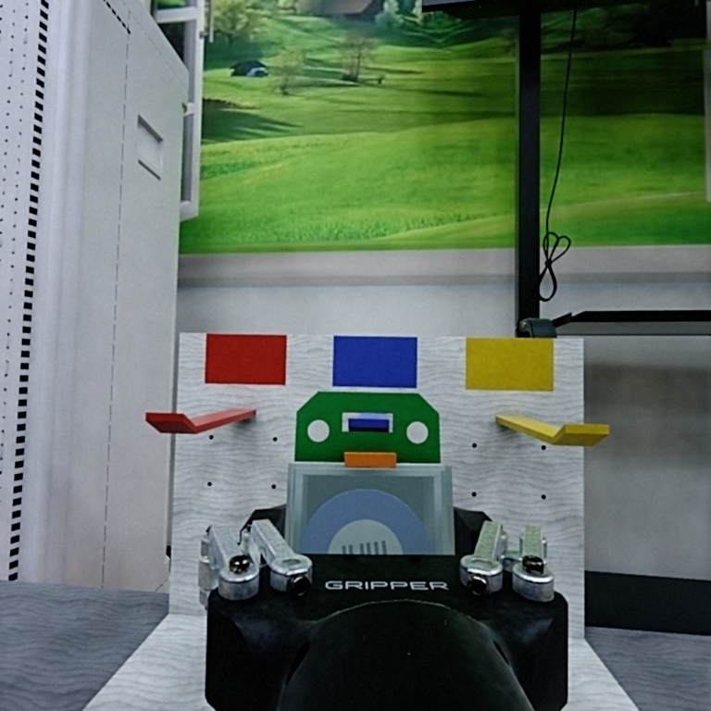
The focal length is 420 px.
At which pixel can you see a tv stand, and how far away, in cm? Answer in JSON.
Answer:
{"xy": [526, 240], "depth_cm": 83.9}

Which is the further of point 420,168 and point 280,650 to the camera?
point 420,168

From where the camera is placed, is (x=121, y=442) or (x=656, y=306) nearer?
(x=121, y=442)

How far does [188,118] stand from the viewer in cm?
106.9

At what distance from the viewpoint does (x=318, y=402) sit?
225mm

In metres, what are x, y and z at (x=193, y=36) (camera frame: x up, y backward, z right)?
(0.814, -1.079, -0.415)

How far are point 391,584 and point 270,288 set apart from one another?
96.4 cm

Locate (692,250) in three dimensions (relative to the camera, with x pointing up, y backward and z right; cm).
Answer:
(23.1, -93.0, 74.2)

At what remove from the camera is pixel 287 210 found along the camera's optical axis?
3.383ft

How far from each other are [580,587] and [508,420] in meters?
0.156

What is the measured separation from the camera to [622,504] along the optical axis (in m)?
0.922

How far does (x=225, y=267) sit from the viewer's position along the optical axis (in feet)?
3.416

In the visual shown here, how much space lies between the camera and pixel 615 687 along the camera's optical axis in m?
0.286

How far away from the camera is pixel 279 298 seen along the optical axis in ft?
3.359

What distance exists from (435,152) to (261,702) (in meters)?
1.085

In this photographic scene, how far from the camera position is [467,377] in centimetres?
35.4

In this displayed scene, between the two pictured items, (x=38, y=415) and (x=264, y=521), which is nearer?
(x=264, y=521)

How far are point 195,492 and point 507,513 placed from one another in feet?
0.864
